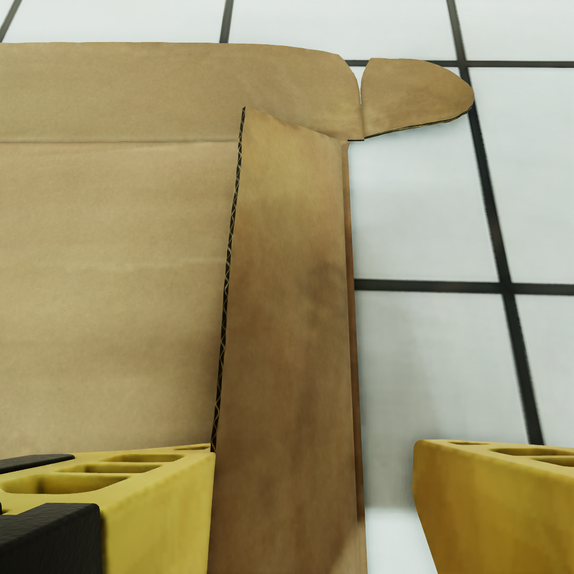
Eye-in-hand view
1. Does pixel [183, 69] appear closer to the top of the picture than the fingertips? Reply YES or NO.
YES.
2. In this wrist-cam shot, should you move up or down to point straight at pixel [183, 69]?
Up.
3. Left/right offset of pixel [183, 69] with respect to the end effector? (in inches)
Left 1.9 inches.
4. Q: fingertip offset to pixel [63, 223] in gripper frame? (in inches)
Left 3.3 inches, up 2.3 inches and forward 2.0 inches.
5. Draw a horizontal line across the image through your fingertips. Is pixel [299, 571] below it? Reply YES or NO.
YES.
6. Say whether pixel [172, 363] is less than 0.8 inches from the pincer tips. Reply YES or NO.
NO.
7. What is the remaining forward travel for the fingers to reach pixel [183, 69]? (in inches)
Around 3.2 inches.
